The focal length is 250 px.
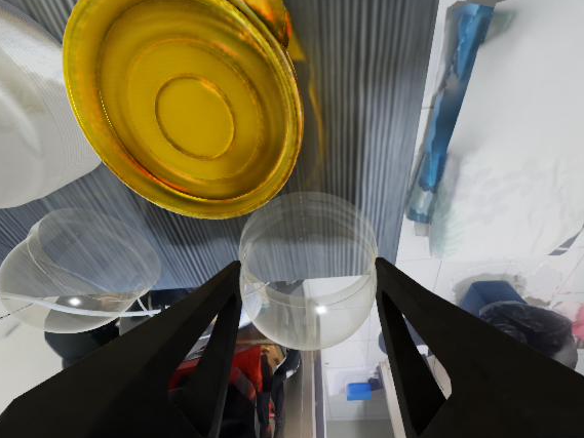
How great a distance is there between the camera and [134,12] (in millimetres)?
69

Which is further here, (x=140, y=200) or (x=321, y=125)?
(x=140, y=200)

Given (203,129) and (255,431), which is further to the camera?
(255,431)

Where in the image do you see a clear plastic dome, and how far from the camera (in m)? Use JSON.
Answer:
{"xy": [307, 279], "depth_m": 0.082}

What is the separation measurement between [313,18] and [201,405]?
14.3 cm

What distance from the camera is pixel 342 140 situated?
4.57 inches

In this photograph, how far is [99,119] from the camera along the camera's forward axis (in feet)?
0.268

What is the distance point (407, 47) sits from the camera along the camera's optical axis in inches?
3.80

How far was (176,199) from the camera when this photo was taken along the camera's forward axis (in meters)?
0.094

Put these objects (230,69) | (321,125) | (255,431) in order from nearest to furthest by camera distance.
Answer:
(230,69)
(321,125)
(255,431)

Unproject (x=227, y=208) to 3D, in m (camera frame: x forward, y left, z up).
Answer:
(0.093, 0.023, 0.003)

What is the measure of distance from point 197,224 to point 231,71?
9.3 centimetres

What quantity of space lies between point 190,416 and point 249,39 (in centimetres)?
11.8

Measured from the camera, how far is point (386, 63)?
0.327ft

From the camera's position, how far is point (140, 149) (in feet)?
0.290

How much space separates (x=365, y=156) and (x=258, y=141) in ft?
0.196

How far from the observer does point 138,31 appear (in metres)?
0.071

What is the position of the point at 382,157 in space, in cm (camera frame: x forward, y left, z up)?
(11.9, -4.4, 2.9)
